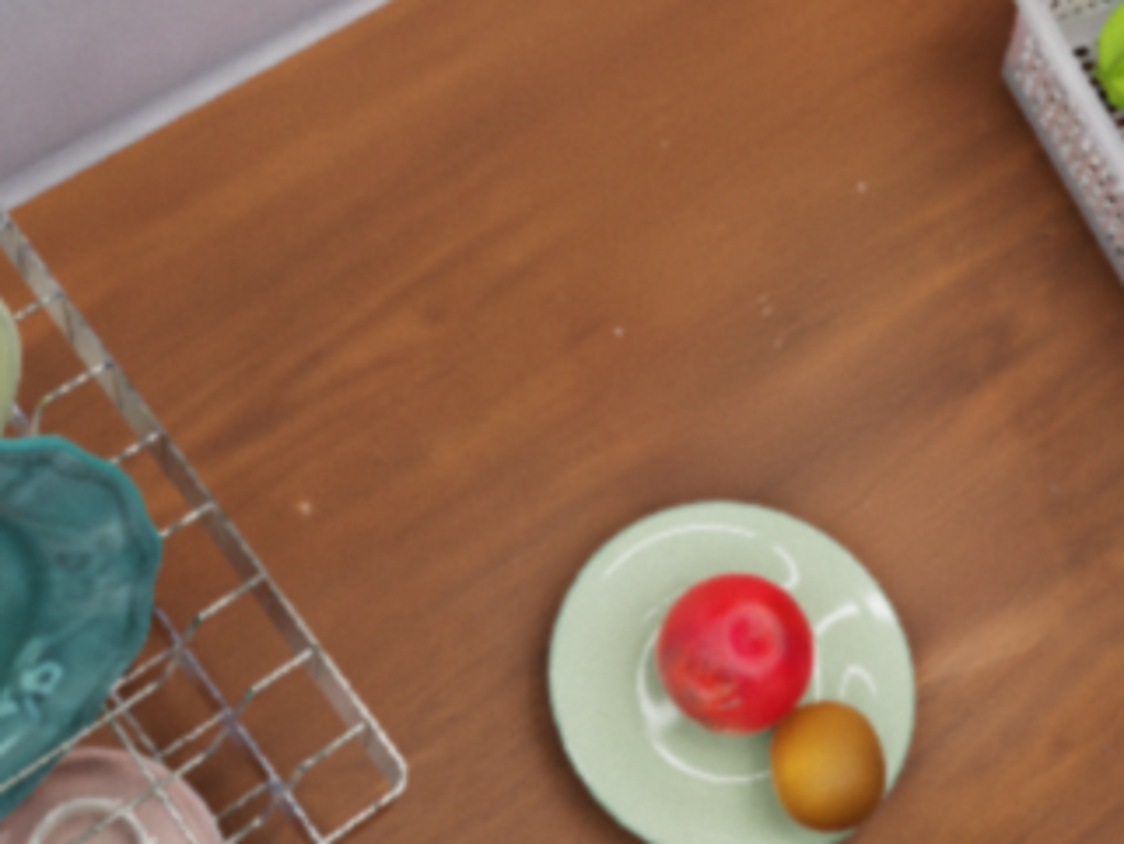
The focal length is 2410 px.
1. How wide do my fingers need to spread to hold the red round fruit at pixel x=705, y=646?
7.7 cm
2. Tell me how wide the small brown round fruit at pixel x=828, y=786 is.
5.4 cm
3. distance from camera to the small brown round fruit at pixel x=828, y=786?
113.3 cm
